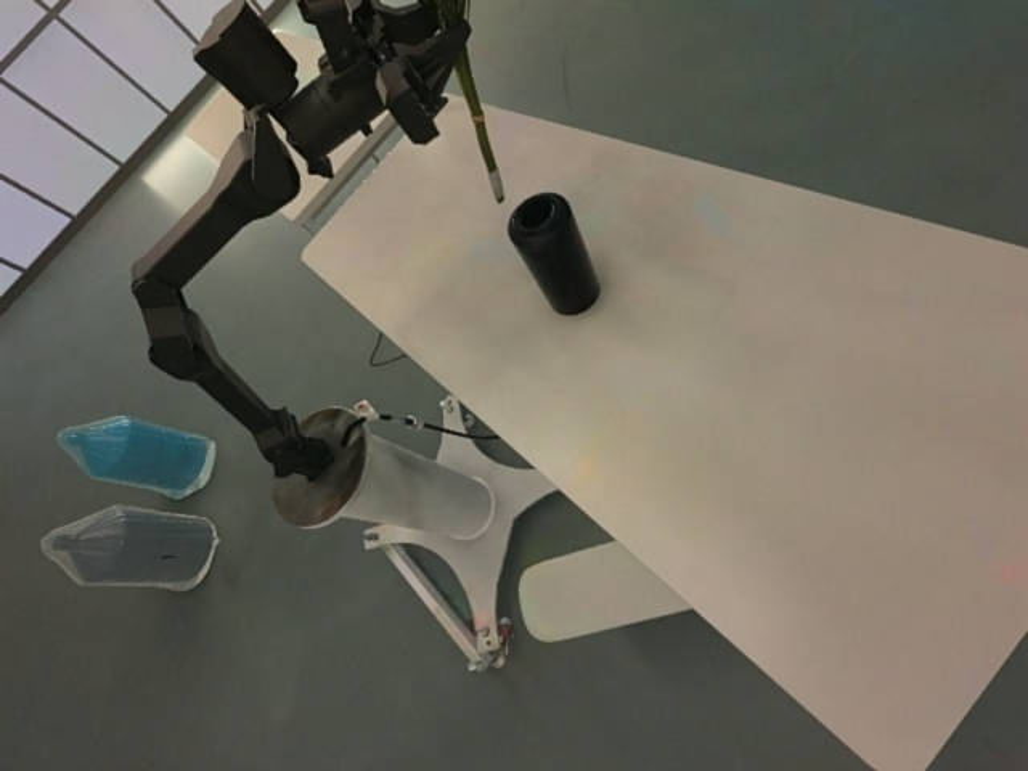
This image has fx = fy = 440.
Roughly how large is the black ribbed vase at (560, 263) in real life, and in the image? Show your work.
Actual size ≈ 20.5 cm
Edges: (527, 197), (584, 311)
Apparent size = √((584 - 527)² + (311 - 197)²) = 127 px
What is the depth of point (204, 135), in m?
1.769
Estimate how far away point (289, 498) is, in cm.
85.4
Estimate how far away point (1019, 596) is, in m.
0.425
